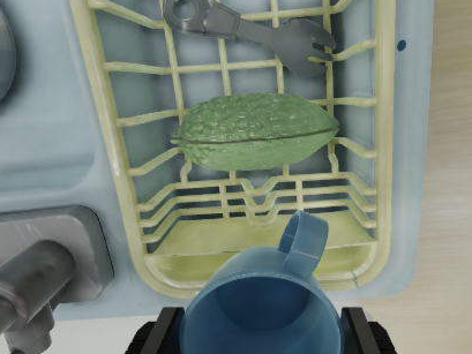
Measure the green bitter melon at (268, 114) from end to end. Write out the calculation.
True span ≈ 8.2 cm
Edges: (182, 121), (326, 110)
Span in the image = √((326 - 182)² + (121 - 110)²) = 144 px
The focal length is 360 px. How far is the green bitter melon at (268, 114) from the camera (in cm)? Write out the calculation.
Distance = focal length · true span / span in the image = 360 · 8.2 / 144 = 20.5 cm
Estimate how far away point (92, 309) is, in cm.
21.9
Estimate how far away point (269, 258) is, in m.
0.136
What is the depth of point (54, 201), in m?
0.195
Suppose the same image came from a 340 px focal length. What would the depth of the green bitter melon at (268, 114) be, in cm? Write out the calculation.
Distance = focal length · true span / span in the image = 340 · 8.2 / 144 = 19.4 cm
